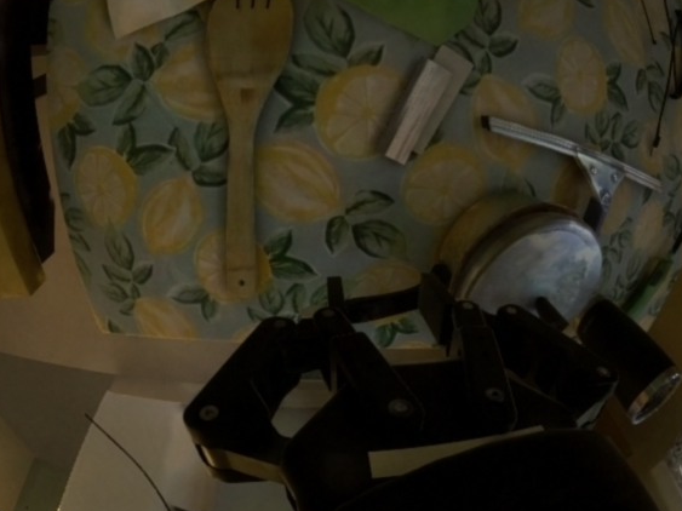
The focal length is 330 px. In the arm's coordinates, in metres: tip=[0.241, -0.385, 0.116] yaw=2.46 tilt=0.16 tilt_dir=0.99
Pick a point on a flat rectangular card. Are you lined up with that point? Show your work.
Flat rectangular card: pixel (460, 69)
Where the gripper would land: (353, 209)
Gap right in the picture ≈ 0.086 m
Gap up in the picture ≈ 0.126 m
Picture right, in the arm's axes = (cos(yaw), sin(yaw)) = (cos(2.46), sin(2.46)) = (-0.777, 0.630)
Picture up, in the arm's axes = (-sin(yaw), cos(yaw)) = (-0.630, -0.777)
Move = gap right · picture right + gap up · picture up = 0.086 · (-0.777, 0.630) + 0.126 · (-0.630, -0.777) = (-0.146, -0.044) m
New position = tip + move = (0.241, -0.385) + (-0.146, -0.044) = (0.095, -0.429) m
Distance to move = √((-0.146)² + (-0.044)²) = 0.152 m
Lined up (within 0.02 m)? 0.152 ≥ 0.02, so no
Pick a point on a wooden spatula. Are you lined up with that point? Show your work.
Wooden spatula: pixel (245, 42)
Where the gripper would land: (353, 209)
Gap right in the picture ≈ -0.082 m
Gap up in the picture ≈ 0.144 m
Picture right, in the arm's axes = (cos(yaw), sin(yaw)) = (cos(2.46), sin(2.46)) = (-0.777, 0.630)
Picture up, in the arm's axes = (-sin(yaw), cos(yaw)) = (-0.630, -0.777)
Move = gap right · picture right + gap up · picture up = -0.082 · (-0.777, 0.630) + 0.144 · (-0.630, -0.777) = (-0.027, -0.164) m
New position = tip + move = (0.241, -0.385) + (-0.027, -0.164) = (0.214, -0.549) m
Distance to move = √((-0.027)² + (-0.164)²) = 0.166 m
Lined up (within 0.02 m)? 0.166 ≥ 0.02, so no
